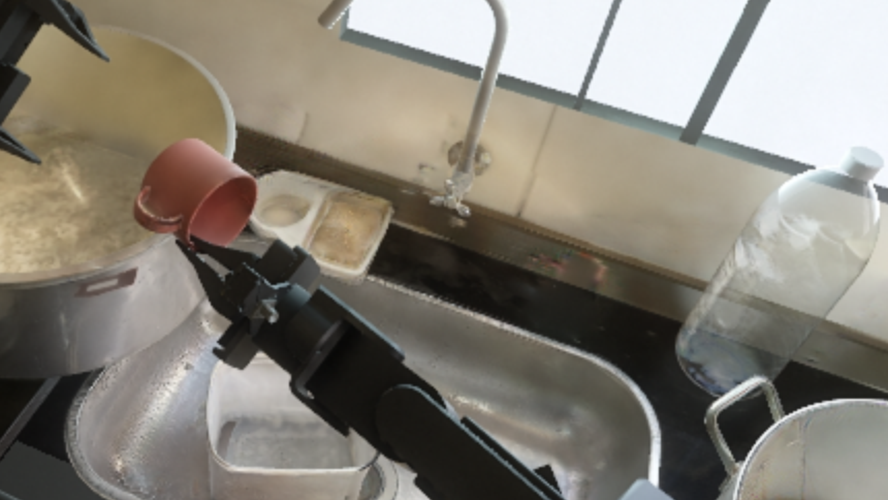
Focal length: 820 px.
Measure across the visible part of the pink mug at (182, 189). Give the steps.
True span ≈ 9.7 cm
Edge pixels: (147, 171), (247, 222)
Apparent span = √((247 − 147)² + (222 − 171)²) = 112 px
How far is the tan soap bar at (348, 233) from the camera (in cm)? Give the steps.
True span ≈ 6.4 cm
Edge pixels: (322, 222), (369, 243)
Apparent span = √((369 − 322)² + (243 − 222)²) = 51 px
Distance = focal length × true span ÷ apparent span = 820 × 6.4 ÷ 51 = 102.9 cm
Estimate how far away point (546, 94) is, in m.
0.922
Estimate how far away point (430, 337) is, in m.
1.013
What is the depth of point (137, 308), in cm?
79.2
